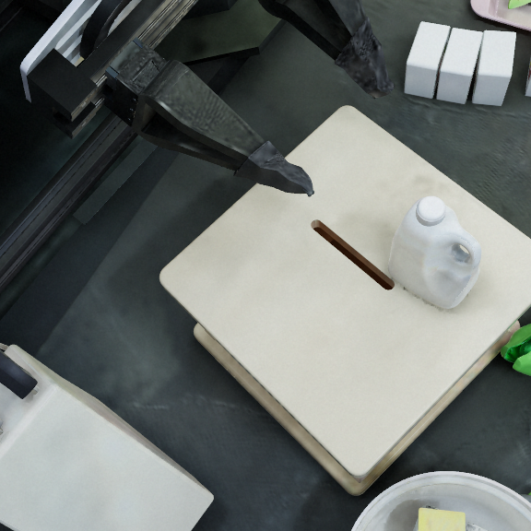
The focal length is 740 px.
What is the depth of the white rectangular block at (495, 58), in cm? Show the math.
Physical size ≈ 5.0 cm
Endpoints: (489, 104), (499, 31)
Size in the image = √((499 − 489)² + (104 − 31)²) = 74 px
Depth = focal length × physical size ÷ size in the image = 740 × 5.0 ÷ 74 = 50.0 cm
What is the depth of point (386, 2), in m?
0.580
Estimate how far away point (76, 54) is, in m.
0.321
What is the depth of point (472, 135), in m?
0.523
